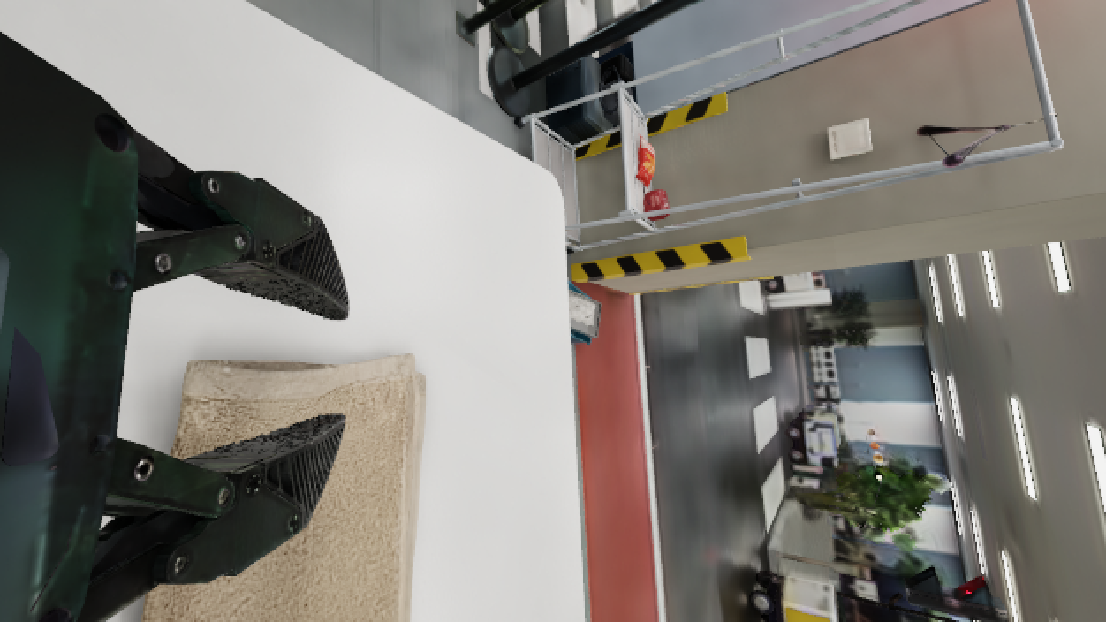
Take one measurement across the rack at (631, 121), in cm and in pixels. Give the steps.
Physical size ≈ 59.2 cm
Edge pixels: (765, 35), (820, 199)
Size in the image = sqrt((820 - 765)^2 + (199 - 35)^2) = 173 px
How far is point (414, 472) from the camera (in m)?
0.342
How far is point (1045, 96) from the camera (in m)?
1.169
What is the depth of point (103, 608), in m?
0.080
